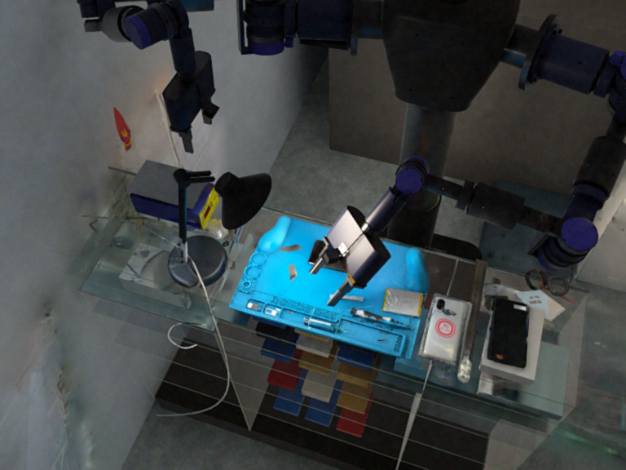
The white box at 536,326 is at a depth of 5 ft.
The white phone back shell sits 5 ft from the camera.
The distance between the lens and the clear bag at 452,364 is 4 ft.
